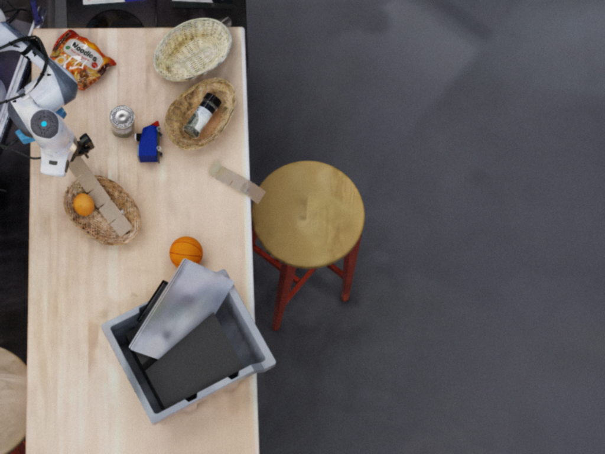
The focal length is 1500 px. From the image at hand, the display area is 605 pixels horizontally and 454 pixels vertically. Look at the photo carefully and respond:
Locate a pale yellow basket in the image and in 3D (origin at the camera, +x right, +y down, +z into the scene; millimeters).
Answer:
[206, 49], at (-270, -497, 4208)

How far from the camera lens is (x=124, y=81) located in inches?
164.07

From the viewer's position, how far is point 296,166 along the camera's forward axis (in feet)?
14.57

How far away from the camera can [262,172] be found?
5180 mm

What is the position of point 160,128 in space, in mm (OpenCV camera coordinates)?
(-385, -267, 4066)

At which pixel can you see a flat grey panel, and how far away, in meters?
(189, 284), 3.761 meters

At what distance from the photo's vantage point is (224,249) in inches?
158.61

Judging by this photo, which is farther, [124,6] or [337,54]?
[337,54]

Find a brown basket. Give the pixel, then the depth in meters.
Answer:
(207, 128), 4.136 meters

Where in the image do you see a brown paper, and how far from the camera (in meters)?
(78, 165), 3.994 meters

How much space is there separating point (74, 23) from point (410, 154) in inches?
50.20

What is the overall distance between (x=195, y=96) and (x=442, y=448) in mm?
1537

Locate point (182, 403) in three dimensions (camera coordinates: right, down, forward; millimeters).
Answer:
(-297, 437, 3715)

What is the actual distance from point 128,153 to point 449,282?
145.2 cm

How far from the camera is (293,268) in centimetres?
441.2

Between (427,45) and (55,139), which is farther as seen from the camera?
(427,45)

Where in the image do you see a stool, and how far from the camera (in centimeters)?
(293, 204), 440.4 centimeters

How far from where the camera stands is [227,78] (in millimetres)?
4192

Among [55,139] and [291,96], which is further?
[291,96]

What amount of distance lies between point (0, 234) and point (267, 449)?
1155 millimetres

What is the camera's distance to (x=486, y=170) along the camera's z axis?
5239mm

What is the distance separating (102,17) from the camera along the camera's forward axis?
16.493 feet
